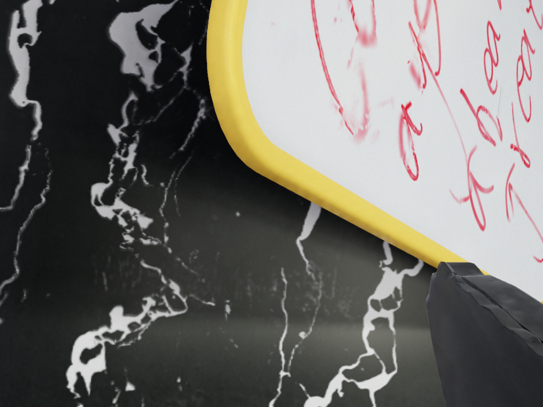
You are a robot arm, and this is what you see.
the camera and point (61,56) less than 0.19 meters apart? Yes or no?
no
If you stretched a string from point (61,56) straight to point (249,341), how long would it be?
0.157 meters
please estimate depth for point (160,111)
0.403 meters
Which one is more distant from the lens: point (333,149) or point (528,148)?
point (528,148)
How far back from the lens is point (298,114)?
0.203 meters
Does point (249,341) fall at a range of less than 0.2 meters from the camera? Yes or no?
no
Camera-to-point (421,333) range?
0.408 meters
